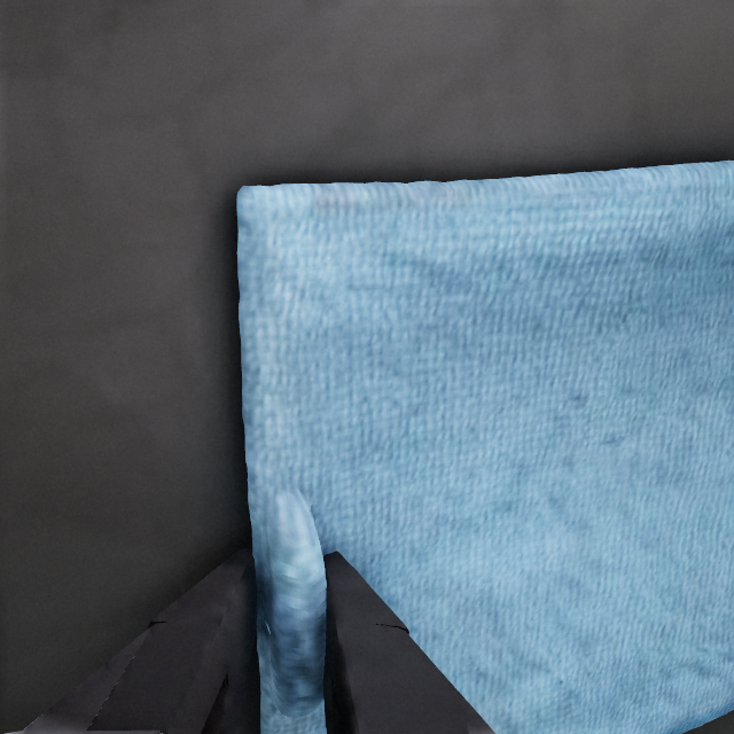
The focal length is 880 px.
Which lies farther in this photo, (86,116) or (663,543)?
(663,543)

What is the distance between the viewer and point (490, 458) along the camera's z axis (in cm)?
17.7

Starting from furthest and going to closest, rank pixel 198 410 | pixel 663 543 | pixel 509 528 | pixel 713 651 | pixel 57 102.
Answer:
1. pixel 713 651
2. pixel 663 543
3. pixel 509 528
4. pixel 198 410
5. pixel 57 102

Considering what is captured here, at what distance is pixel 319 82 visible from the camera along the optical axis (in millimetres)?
146

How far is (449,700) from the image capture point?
0.123 m

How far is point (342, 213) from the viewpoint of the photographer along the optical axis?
0.147 m

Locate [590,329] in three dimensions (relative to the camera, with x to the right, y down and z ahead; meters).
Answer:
(0.045, -0.007, 0.177)

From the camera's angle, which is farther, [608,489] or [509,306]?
[608,489]

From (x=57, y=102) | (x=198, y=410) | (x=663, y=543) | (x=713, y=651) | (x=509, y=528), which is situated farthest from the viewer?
(x=713, y=651)

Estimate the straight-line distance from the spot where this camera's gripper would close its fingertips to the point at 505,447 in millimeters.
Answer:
52

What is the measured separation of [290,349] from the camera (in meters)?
0.152

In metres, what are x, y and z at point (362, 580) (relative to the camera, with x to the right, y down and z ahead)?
(-0.001, 0.038, 0.155)

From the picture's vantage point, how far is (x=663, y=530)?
0.205 metres

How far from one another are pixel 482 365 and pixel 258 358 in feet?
0.146

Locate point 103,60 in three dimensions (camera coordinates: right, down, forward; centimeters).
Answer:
(-3.9, -4.6, 13.2)

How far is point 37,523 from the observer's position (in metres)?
0.151

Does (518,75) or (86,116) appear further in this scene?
(518,75)

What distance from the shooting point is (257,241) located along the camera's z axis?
14.3 cm

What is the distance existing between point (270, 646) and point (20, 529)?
0.049m

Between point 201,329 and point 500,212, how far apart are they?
0.188ft

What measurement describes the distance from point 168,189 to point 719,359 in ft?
0.408

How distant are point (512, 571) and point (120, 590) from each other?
0.082m

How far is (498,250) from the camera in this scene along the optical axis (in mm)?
161

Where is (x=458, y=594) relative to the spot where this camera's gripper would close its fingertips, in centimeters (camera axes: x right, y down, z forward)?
(3.3, 0.3, 1.8)

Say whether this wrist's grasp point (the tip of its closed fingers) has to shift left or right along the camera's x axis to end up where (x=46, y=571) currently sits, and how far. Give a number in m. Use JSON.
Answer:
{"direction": "left", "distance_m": 0.042}

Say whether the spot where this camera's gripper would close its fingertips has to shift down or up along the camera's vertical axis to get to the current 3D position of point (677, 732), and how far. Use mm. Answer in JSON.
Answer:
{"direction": "down", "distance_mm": 53}

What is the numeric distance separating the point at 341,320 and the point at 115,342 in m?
0.038
